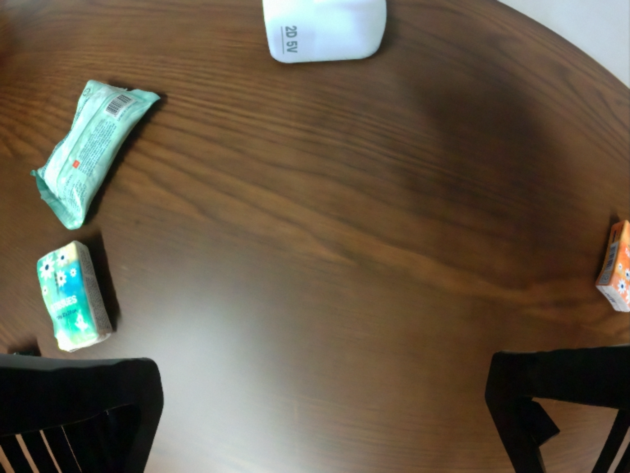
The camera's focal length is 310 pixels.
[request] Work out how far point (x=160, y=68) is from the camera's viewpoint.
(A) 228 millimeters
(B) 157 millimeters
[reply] (A)
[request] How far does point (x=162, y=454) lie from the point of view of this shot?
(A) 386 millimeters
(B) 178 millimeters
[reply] (B)
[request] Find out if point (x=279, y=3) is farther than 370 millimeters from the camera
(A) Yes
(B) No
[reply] (B)
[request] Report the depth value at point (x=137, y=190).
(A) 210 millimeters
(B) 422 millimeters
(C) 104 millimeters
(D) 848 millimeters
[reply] (A)
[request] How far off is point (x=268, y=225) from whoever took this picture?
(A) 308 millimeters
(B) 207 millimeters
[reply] (B)
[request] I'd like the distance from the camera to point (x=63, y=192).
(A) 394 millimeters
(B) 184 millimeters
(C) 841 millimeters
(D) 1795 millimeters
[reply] (B)
